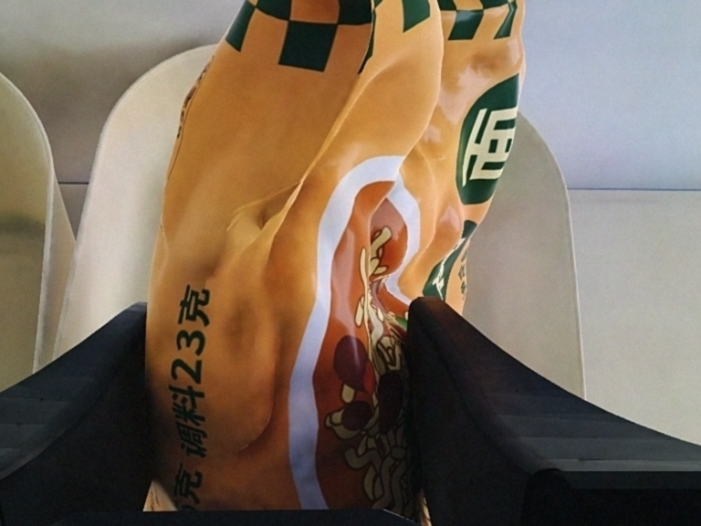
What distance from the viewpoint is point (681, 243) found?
448 millimetres

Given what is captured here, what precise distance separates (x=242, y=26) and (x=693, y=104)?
0.342 m

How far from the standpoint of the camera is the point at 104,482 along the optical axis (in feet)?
0.284

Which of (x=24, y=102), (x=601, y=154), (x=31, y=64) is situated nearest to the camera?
(x=24, y=102)

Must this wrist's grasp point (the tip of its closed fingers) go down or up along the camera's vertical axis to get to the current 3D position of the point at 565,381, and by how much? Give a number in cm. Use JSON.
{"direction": "down", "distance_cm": 2.9}

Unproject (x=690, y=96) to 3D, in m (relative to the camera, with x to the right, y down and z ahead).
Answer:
(0.169, -0.083, 0.349)

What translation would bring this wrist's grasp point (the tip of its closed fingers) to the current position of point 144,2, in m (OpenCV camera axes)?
(-0.065, -0.111, 0.122)

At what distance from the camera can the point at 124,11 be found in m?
0.252

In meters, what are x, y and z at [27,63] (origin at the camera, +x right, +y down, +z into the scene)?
(-0.134, -0.083, 0.276)

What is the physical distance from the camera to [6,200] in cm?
33.9

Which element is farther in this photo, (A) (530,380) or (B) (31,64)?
(B) (31,64)

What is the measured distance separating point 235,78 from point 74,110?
263mm

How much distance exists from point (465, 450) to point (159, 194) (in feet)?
0.869

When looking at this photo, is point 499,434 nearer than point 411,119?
Yes

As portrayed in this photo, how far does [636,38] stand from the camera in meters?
0.299

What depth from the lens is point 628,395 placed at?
40.6 centimetres

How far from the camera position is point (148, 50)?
27.5 cm

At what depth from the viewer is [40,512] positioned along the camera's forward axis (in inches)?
2.55

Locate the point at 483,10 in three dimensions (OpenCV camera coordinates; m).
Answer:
(0.024, -0.046, 0.126)

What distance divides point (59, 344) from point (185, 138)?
149mm

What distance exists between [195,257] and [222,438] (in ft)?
0.086

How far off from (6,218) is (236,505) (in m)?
0.316

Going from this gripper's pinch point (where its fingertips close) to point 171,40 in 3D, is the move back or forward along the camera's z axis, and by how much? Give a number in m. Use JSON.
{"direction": "forward", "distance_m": 0.145}

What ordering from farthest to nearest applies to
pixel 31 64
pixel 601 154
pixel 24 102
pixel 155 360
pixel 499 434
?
pixel 601 154, pixel 31 64, pixel 24 102, pixel 155 360, pixel 499 434

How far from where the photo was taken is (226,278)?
8.5cm

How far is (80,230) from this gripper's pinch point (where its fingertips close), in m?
0.129

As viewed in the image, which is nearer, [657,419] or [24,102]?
[24,102]
